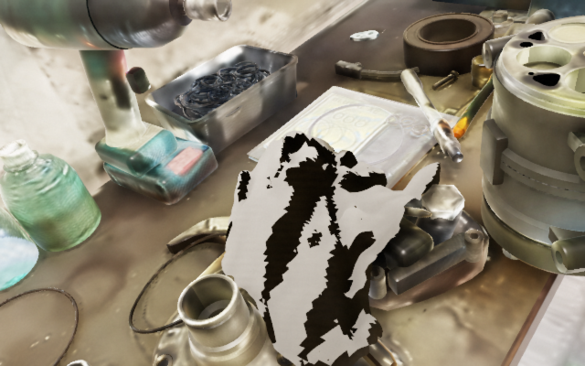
(1) What depth would a depth sensor at the camera report for the crumpled rag at 310,267?
Solution: Around 282 millimeters.
(2) depth from camera for the green bottle at 62,216
Solution: 410 millimeters from the camera.
(3) please estimate depth for the spot at 291,86
Solution: The depth is 541 millimeters.
(4) From this vantage point, how far off is the spot at 581,221?
Solution: It's roughly 266 millimeters from the lens.
(5) Does the spot at 151,160 sit beyond the 870 millimeters mark from the camera? True or false?
Solution: False
